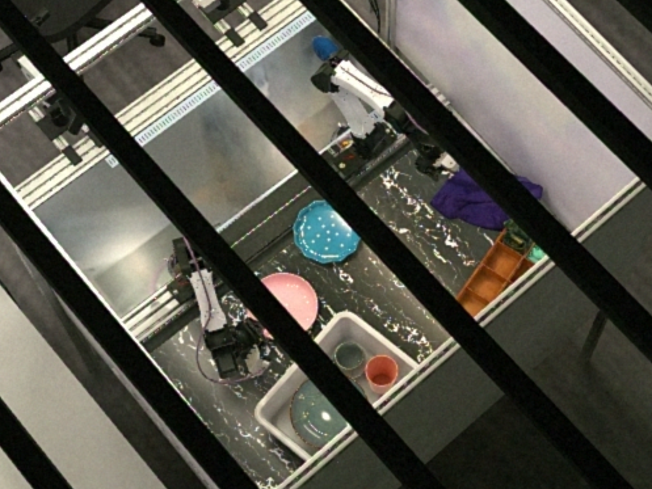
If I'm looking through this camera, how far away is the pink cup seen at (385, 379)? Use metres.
Approximately 4.16 metres
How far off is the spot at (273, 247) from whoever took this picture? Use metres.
Approximately 4.33 metres
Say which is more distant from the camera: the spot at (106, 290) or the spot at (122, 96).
The spot at (122, 96)
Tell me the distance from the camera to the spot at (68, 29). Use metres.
Approximately 4.93 metres
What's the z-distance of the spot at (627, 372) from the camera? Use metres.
Approximately 4.94 metres
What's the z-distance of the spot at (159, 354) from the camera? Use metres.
Approximately 4.21 metres
